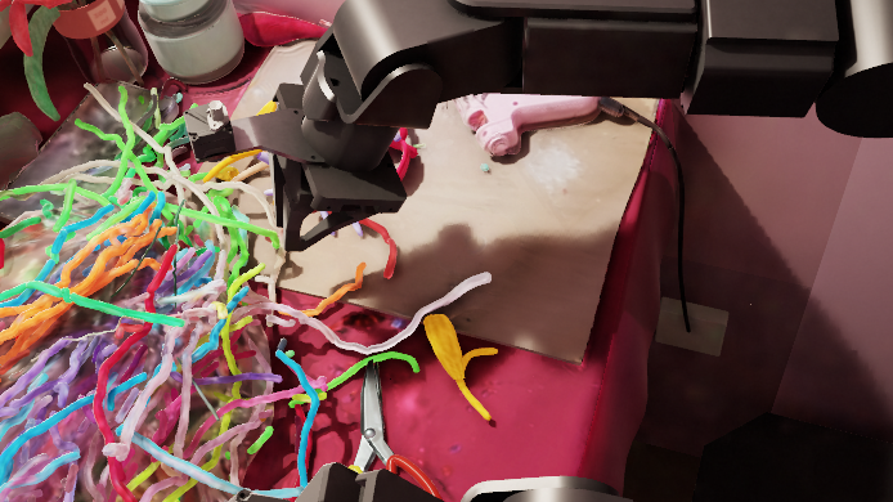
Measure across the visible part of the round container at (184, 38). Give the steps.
Actual size ≈ 7.9 cm
Opposite edges: (151, 50), (239, 19)
Size in pixels = √((239 - 151)² + (50 - 19)²) = 93 px
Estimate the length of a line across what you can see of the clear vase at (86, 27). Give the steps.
Actual size ≈ 5.7 cm
Opposite edges: (64, 39), (125, 8)
Size in pixels = √((125 - 64)² + (39 - 8)²) = 68 px
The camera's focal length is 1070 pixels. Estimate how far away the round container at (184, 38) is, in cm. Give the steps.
Depth = focal length · actual size / size in pixels = 1070 · 7.9 / 93 = 90.9 cm
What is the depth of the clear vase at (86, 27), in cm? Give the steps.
Depth = focal length · actual size / size in pixels = 1070 · 5.7 / 68 = 89.7 cm
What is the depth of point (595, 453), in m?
0.752
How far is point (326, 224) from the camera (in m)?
0.741
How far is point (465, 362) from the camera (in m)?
0.768
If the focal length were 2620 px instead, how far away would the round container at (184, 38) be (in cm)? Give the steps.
Depth = focal length · actual size / size in pixels = 2620 · 7.9 / 93 = 222.6 cm
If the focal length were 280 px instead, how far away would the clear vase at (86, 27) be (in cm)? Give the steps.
Depth = focal length · actual size / size in pixels = 280 · 5.7 / 68 = 23.5 cm
